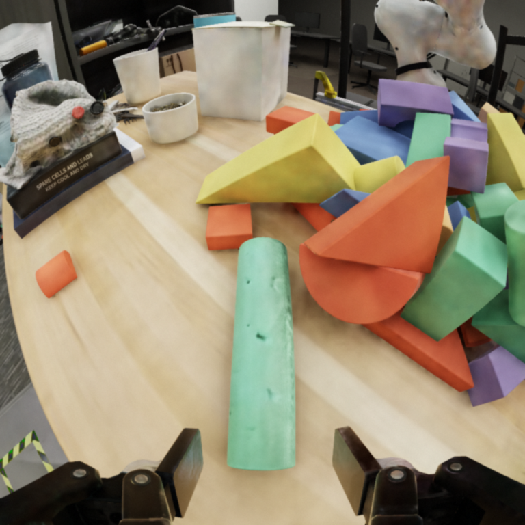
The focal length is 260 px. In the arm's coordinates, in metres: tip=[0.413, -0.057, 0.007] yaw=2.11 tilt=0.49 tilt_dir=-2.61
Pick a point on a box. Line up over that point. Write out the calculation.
Box: at (243, 61)
Going straight down, the gripper lands at: (266, 441)
Error right in the picture: about -0.030 m
Error up in the picture: about 0.419 m
Picture right, in the arm's axes = (cos(yaw), sin(yaw)) = (cos(2.11), sin(2.11)) = (-0.513, 0.858)
Picture up, in the arm's axes = (-sin(yaw), cos(yaw)) = (-0.858, -0.513)
Move = error right * picture right + error up * picture up = -0.030 * (-0.513, 0.858) + 0.419 * (-0.858, -0.513) = (-0.344, -0.241) m
Goal = tip + move = (0.413, -0.057) + (-0.344, -0.241) = (0.069, -0.298) m
Distance to move = sqrt((-0.344)^2 + (-0.241)^2) = 0.420 m
Lined up already (within 0.02 m)? 0.420 >= 0.02, so no
